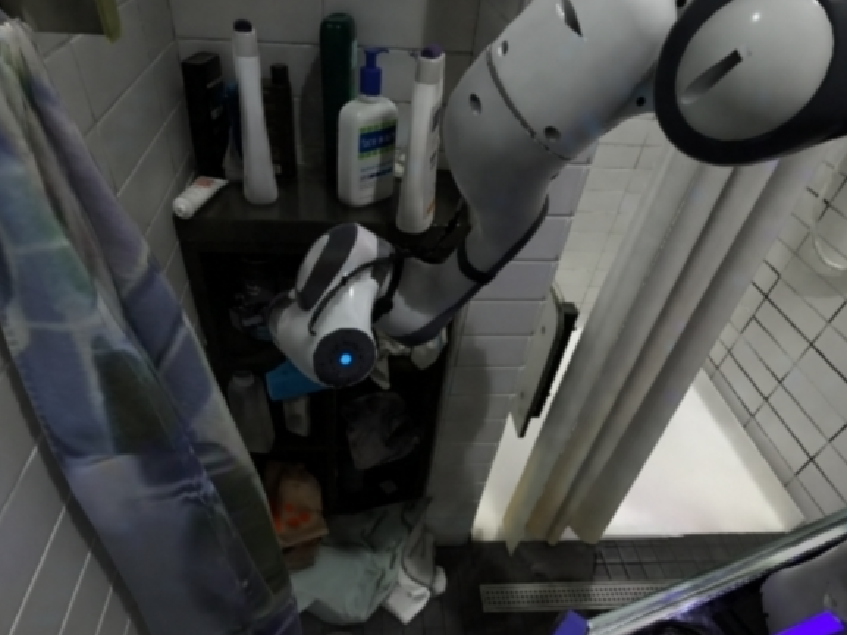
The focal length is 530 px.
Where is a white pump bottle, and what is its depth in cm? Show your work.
Pixel: (379, 125)
Opposite edges: (367, 104), (367, 204)
Apparent size = 204 - 104 = 100 px
Real size ≈ 14.0 cm
Distance = focal length · real size / apparent size = 530 · 14.0 / 100 = 74.2 cm
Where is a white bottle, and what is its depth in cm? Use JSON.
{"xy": [413, 181], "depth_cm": 71.4}
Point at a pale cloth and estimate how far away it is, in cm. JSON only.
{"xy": [342, 562], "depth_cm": 126.0}
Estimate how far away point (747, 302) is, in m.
1.709
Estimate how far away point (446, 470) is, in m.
1.208
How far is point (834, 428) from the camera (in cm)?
140.6
